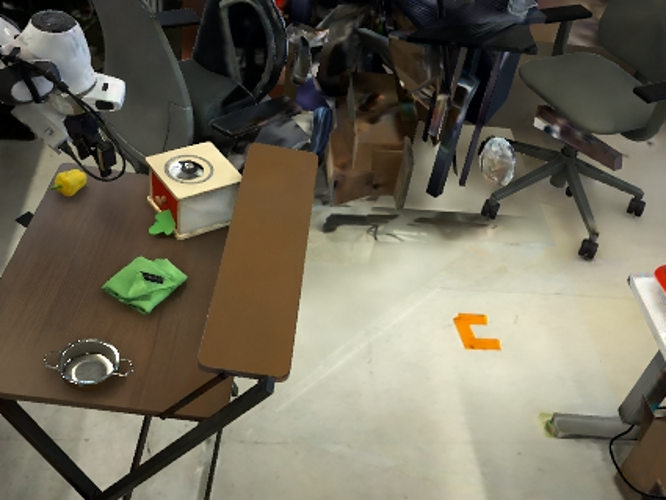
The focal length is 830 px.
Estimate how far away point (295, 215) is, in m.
1.641
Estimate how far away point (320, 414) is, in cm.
232.5
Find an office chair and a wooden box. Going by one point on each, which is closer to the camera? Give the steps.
Office chair: pixel (571, 88), depth ≈ 291.9 cm
Wooden box: pixel (204, 198), depth ≈ 168.8 cm
Depths: 168.8 < 291.9
Closer: wooden box
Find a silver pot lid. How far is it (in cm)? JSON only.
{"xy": [191, 171], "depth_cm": 170.2}
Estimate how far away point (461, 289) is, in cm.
281.4
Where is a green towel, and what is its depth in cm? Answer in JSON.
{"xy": [157, 279], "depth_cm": 157.2}
